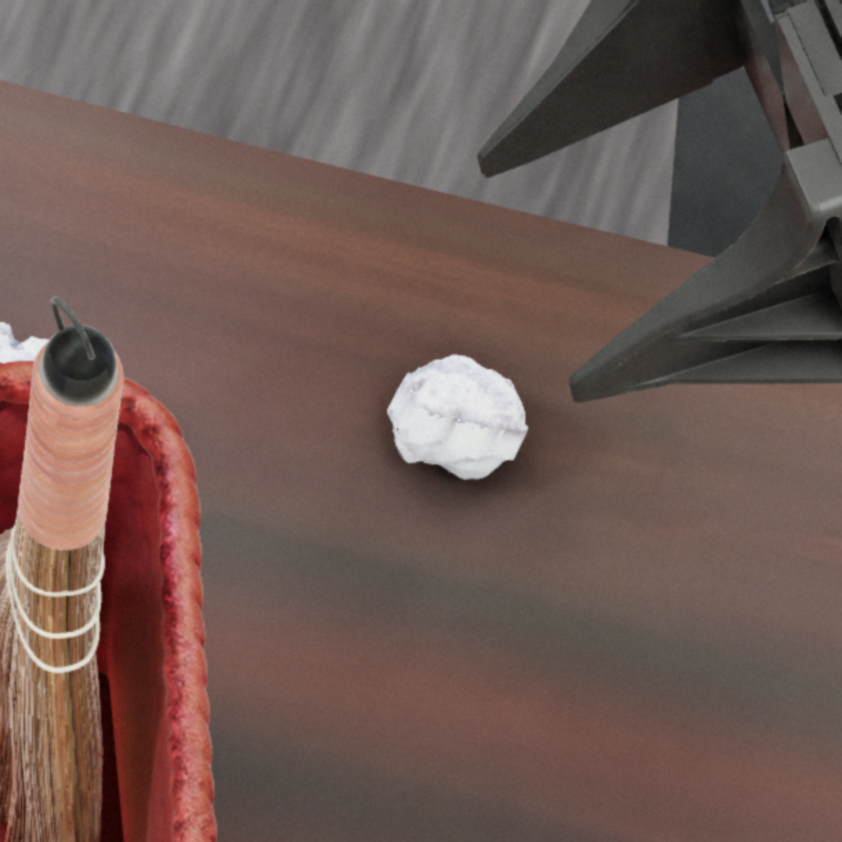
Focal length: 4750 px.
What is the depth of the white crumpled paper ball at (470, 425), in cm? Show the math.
True span ≈ 4.6 cm
Opposite edges: (398, 389), (518, 449)
Apparent span = √((518 − 398)² + (449 − 389)²) = 134 px
Depth = focal length × true span / apparent span = 4750 × 4.6 / 134 = 163.1 cm
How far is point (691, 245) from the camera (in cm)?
185.7
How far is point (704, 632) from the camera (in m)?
1.61
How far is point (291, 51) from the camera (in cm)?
260.7
